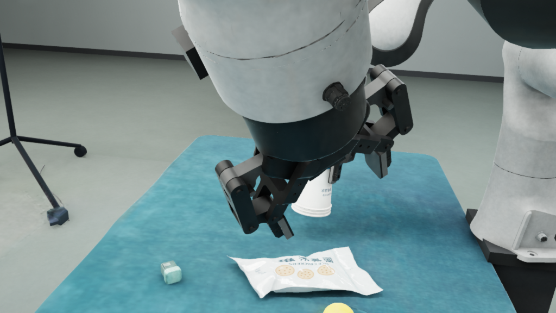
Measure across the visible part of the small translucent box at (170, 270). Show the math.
Real span ≈ 3.6 cm
Opposite edges: (168, 261), (174, 282)
Apparent span = √((174 − 168)² + (282 − 261)²) = 22 px
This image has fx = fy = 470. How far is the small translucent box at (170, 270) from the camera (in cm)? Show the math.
Depth = focal length × real span / apparent span = 470 × 3.6 / 22 = 76.9 cm
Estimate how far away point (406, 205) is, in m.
1.025
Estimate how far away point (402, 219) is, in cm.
96.0
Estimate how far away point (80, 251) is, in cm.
208.3
